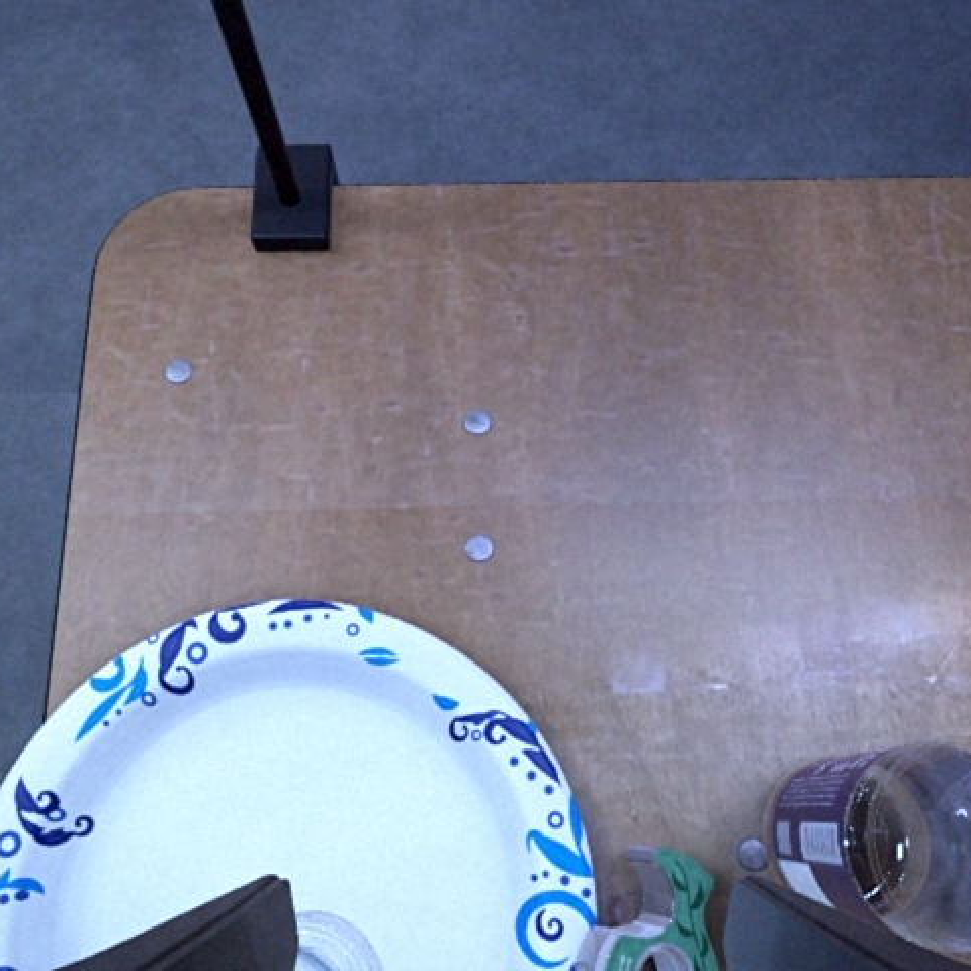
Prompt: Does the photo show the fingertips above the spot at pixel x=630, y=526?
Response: no

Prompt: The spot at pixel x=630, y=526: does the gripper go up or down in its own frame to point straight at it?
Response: down

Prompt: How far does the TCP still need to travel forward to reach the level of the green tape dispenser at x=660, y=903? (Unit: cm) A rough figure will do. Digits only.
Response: 20

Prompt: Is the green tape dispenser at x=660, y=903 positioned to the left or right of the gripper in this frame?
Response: right

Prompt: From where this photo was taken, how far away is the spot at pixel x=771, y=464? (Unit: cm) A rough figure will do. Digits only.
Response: 47

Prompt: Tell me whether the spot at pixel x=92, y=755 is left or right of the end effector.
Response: left

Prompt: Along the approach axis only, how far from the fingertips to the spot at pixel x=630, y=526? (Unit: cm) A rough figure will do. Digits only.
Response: 32

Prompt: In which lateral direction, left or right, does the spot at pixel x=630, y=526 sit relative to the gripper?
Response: right

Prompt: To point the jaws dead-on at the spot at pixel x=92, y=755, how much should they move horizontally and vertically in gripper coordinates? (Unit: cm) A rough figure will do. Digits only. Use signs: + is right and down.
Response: [-17, 21]

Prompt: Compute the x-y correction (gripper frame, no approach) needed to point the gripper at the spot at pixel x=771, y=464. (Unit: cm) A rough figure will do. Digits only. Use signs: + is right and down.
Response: [13, 13]

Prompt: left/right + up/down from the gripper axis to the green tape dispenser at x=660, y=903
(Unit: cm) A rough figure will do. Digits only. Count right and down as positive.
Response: [7, 26]

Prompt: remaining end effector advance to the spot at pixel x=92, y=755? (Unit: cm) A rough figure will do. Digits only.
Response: 23

